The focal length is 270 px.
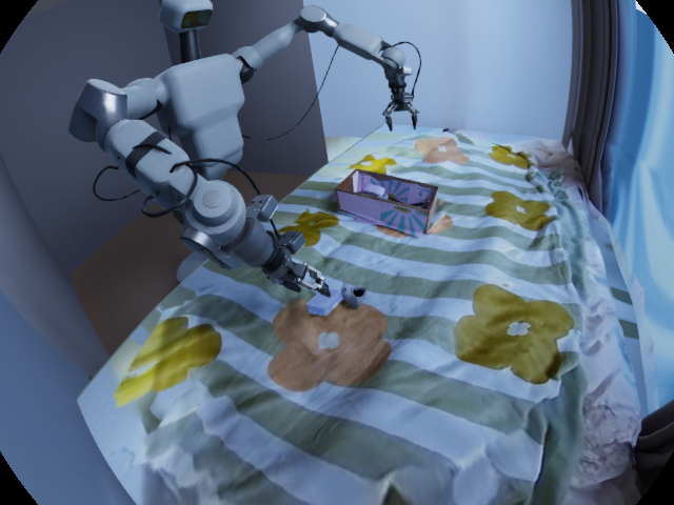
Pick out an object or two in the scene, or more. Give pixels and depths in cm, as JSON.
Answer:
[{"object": "cardboard box", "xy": [424, 194], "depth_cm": 90.6}]

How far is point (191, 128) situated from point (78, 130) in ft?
1.477

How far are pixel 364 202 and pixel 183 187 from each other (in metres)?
0.624

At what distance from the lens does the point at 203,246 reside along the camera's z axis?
0.324 meters

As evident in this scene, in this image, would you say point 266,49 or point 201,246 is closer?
point 201,246

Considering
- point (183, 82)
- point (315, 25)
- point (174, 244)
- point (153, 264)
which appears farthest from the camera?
point (174, 244)

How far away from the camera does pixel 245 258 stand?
39.5 cm

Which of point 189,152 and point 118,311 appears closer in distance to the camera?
point 189,152

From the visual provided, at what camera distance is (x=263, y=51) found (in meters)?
0.790

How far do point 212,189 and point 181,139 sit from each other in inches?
26.51

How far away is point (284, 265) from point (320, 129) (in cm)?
201.3

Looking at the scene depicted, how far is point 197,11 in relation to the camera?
507 millimetres

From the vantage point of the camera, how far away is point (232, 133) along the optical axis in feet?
2.805

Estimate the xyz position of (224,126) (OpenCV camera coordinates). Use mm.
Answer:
(-392, -440, 818)

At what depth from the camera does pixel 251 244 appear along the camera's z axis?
38.5 cm

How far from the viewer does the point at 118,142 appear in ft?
0.936

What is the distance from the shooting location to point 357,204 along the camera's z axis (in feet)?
2.887

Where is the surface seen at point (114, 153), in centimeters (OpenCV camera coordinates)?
(-33.7, -15.0, 29.0)
